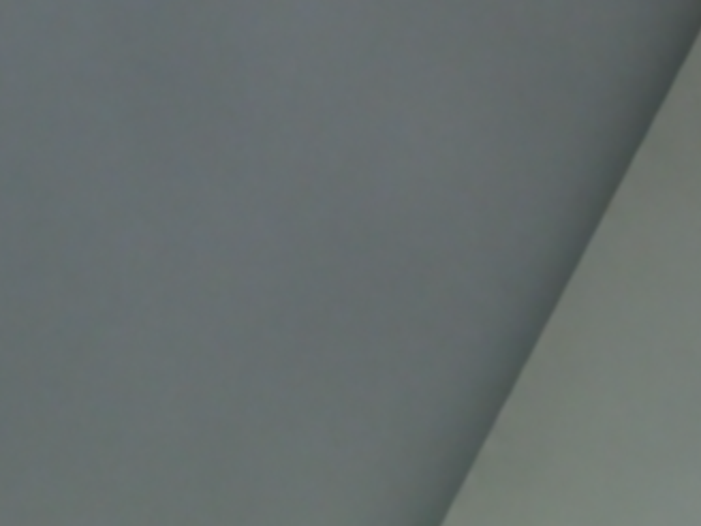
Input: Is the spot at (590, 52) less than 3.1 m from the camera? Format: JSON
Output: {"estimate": true}
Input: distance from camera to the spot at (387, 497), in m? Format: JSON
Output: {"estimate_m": 1.23}
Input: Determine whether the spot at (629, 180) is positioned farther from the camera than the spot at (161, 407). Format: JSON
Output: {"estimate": true}
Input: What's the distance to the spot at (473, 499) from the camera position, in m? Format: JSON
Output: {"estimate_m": 1.26}
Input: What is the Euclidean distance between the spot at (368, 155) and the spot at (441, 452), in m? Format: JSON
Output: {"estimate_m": 0.21}
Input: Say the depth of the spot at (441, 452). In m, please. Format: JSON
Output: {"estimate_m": 1.26}
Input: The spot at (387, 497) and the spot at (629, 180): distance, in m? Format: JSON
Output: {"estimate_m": 0.31}
